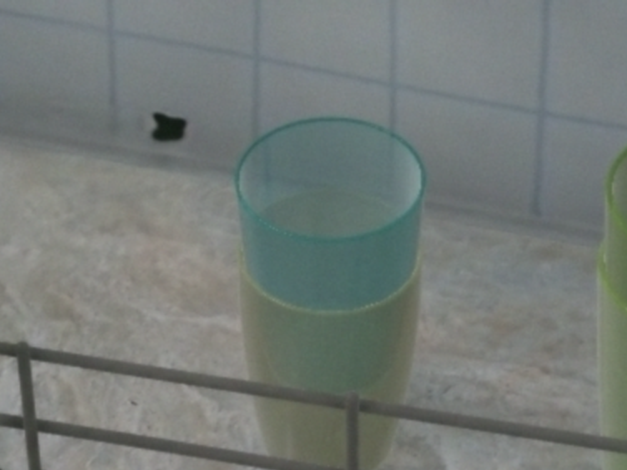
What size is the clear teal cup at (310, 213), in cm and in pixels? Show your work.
Physical size ≈ 7.3 cm
Opposite edges: (238, 213), (422, 213)
Apparent size = 422 - 238 = 184 px
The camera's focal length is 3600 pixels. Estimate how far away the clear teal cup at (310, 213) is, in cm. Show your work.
Depth = focal length · physical size / apparent size = 3600 · 7.3 / 184 = 142.8 cm
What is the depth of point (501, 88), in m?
1.665
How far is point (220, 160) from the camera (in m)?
1.741
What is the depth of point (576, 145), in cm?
167.7
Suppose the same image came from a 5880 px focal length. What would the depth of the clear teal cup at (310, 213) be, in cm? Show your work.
Depth = focal length · physical size / apparent size = 5880 · 7.3 / 184 = 233.3 cm
